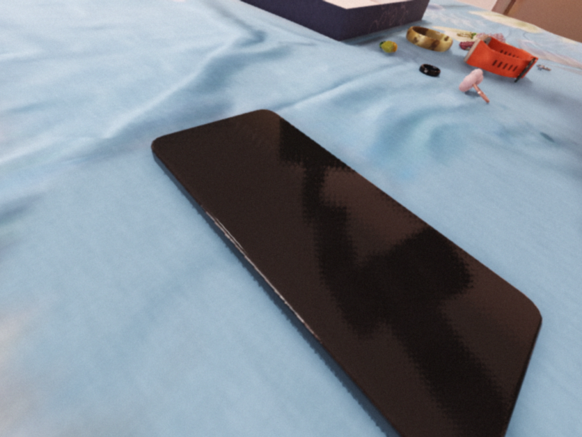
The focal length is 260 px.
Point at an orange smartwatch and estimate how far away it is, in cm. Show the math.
Location: (493, 52)
Edges: (471, 46), (528, 70)
Size in the image = sqrt((528 - 471)**2 + (70 - 46)**2) = 62 px
True size ~ 6.9 cm
Distance from the camera = focal length * true size / size in the image = 260 * 6.9 / 62 = 28.9 cm
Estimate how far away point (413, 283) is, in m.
0.09
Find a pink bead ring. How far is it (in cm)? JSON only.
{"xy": [475, 76], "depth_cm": 24.5}
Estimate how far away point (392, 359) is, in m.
0.07
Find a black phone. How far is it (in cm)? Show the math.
Location: (326, 228)
Edges: (243, 113), (508, 425)
Size in the image = sqrt((508 - 243)**2 + (425 - 113)**2) = 409 px
True size ~ 16.0 cm
Distance from the camera = focal length * true size / size in the image = 260 * 16.0 / 409 = 10.2 cm
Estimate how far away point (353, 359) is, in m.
0.07
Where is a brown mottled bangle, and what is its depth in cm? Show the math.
Location: (429, 38)
Edges: (407, 31), (451, 46)
Size in the image = sqrt((451 - 407)**2 + (46 - 31)**2) = 46 px
True size ~ 6.0 cm
Distance from the camera = focal length * true size / size in the image = 260 * 6.0 / 46 = 33.9 cm
